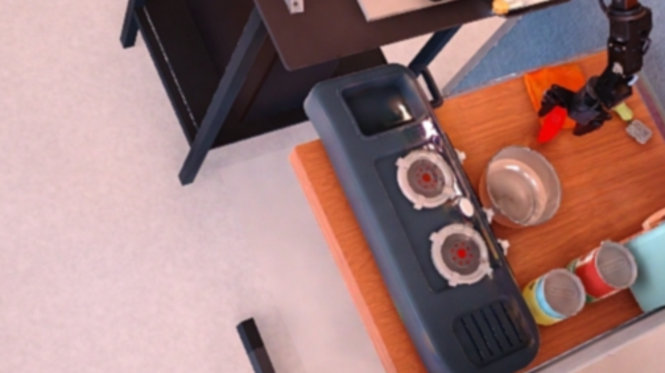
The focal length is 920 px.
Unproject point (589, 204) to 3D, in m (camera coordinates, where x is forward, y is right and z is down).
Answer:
(1.350, 0.380, 0.027)

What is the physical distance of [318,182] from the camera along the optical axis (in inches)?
48.05

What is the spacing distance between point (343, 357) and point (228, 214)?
1.268ft

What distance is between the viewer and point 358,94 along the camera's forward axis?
1.273 metres

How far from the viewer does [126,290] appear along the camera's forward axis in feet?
5.946

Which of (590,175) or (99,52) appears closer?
(590,175)

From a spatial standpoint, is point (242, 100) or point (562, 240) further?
point (242, 100)

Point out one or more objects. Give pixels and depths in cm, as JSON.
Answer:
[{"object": "black toy stove", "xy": [393, 123], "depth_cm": 127.6}, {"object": "silver metal pot", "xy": [519, 170], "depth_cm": 132.5}]

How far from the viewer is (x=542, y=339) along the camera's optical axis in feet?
4.076

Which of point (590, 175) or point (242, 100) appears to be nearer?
point (590, 175)

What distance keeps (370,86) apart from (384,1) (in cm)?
16.5

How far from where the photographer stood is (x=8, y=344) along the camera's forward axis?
1707 millimetres

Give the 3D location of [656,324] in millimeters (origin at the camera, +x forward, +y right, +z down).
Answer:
(1085, 388, 166)

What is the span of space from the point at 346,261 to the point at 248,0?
24.20 inches

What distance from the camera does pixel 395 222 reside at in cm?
118.4

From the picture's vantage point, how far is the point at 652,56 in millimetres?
1544

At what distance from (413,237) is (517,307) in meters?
0.166

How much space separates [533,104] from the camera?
1383 millimetres
